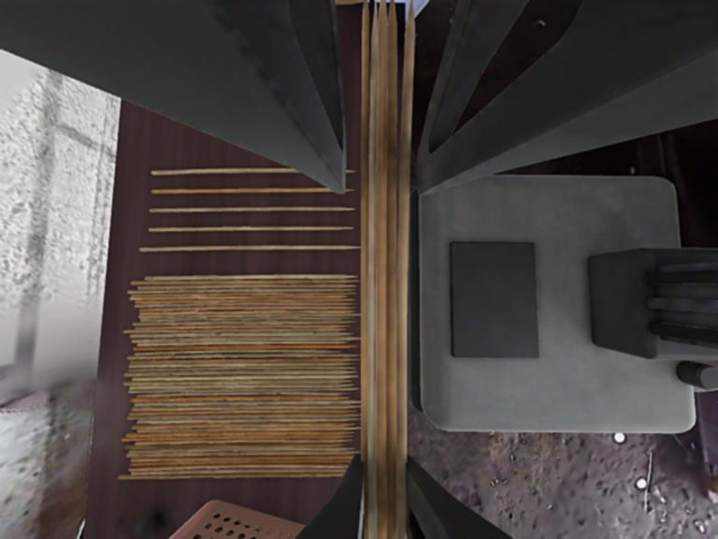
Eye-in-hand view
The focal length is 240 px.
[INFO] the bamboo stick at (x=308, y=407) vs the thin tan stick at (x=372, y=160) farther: bamboo stick
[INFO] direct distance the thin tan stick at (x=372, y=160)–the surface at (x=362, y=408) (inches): 3.5
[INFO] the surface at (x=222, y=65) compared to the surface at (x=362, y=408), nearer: surface at (x=222, y=65)
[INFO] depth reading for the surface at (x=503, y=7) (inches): 1.9
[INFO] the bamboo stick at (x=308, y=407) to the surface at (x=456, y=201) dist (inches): 15.5
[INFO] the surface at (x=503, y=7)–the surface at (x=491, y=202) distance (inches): 17.2
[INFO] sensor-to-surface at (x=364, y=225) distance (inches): 3.4
